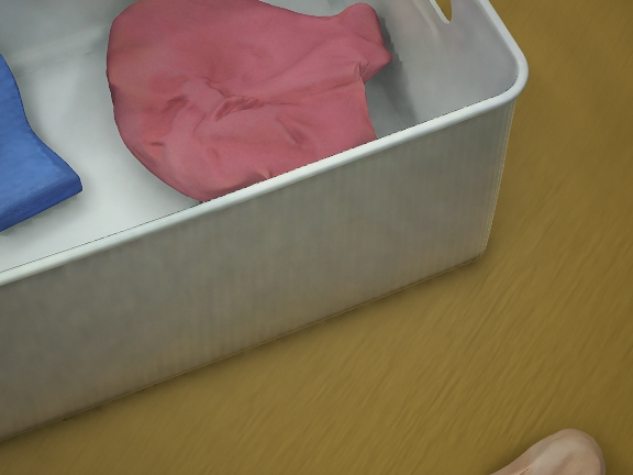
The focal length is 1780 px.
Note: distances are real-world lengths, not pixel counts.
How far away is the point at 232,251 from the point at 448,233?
0.475 feet

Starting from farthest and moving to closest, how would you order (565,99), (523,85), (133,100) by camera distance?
1. (565,99)
2. (133,100)
3. (523,85)

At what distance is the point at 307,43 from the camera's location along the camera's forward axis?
106.8 cm

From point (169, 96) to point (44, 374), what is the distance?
19.6 cm

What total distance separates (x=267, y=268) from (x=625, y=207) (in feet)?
0.803

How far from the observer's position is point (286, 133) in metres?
1.013

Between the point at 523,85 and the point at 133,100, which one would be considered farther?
the point at 133,100

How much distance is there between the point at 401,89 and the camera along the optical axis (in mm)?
1095

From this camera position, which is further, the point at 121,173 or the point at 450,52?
the point at 121,173

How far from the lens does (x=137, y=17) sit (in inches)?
42.99

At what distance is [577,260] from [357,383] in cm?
15.4

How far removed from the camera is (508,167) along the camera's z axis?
1081 mm

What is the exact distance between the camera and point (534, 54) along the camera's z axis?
113.3 centimetres

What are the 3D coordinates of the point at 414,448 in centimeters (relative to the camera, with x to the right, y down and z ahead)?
(5.3, 11.4, 97.1)

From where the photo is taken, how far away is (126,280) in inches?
35.17

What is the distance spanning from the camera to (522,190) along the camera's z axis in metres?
1.071

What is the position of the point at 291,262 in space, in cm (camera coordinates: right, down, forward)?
(-1.3, 1.3, 94.8)

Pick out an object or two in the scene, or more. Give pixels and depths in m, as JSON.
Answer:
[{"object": "blue sponge", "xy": [15, 183], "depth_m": 1.045}]
